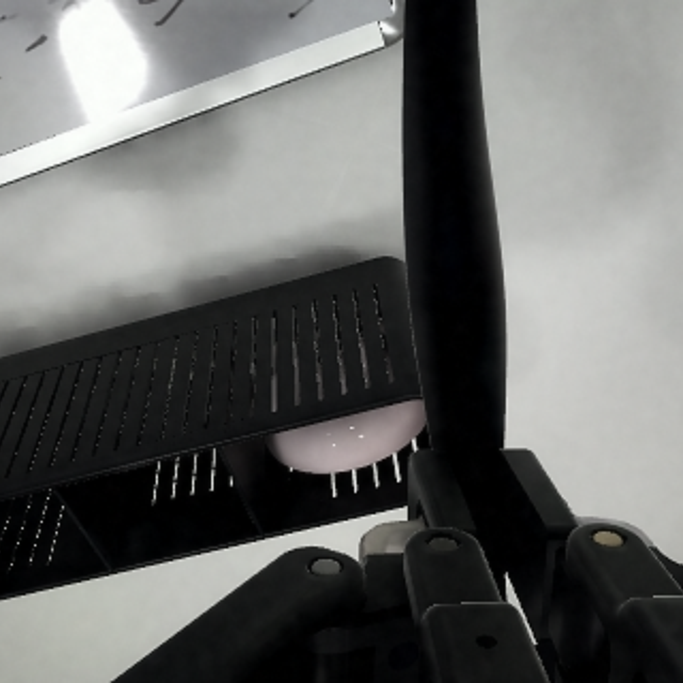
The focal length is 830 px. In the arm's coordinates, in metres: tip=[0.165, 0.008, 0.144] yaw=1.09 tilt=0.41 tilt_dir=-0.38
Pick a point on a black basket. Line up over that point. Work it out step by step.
Black basket: pixel (191, 355)
Going straight down, the gripper lands at: (363, 75)
Gap right in the image ≈ -0.080 m
Gap up in the image ≈ -0.117 m
Image right, in the arm's axes = (cos(yaw), sin(yaw)) = (cos(1.09), sin(1.09)) = (0.462, 0.887)
Image up, in the arm's axes = (-sin(yaw), cos(yaw)) = (-0.887, 0.462)
Move = gap right × image right + gap up × image up = -0.080 × (0.462, 0.887) + (-0.117) × (-0.887, 0.462) = (0.067, -0.125) m
Goal = tip + move = (0.165, 0.008) + (0.067, -0.125) = (0.232, -0.117) m
Distance to move = √(0.067² + (-0.125)²) = 0.142 m
Lined up to begin with (within 0.02 m)? 0.142 ≥ 0.02, so no
